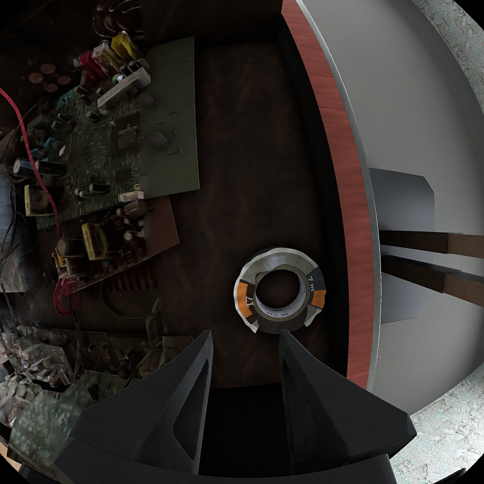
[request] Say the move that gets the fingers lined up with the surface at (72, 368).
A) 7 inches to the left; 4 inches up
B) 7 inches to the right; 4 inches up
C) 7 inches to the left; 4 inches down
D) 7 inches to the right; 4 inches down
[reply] C) 7 inches to the left; 4 inches down
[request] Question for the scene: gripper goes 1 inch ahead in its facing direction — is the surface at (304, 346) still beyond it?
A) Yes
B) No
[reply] A) Yes
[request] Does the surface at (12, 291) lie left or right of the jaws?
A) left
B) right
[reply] A) left
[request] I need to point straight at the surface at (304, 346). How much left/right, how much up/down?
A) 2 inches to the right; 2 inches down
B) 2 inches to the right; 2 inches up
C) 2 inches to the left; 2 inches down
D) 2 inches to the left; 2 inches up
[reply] A) 2 inches to the right; 2 inches down
